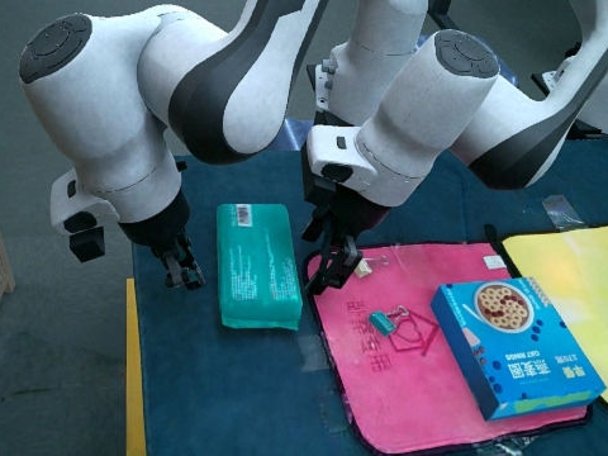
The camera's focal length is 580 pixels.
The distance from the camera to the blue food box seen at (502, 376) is 65.6 centimeters.
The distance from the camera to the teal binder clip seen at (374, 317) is 72.1 centimeters.
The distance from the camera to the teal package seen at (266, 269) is 70.7 centimeters.
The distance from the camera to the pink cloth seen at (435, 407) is 66.2 centimeters.
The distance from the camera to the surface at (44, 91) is 43.9 centimeters.
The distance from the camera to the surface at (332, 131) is 64.0 centimeters.
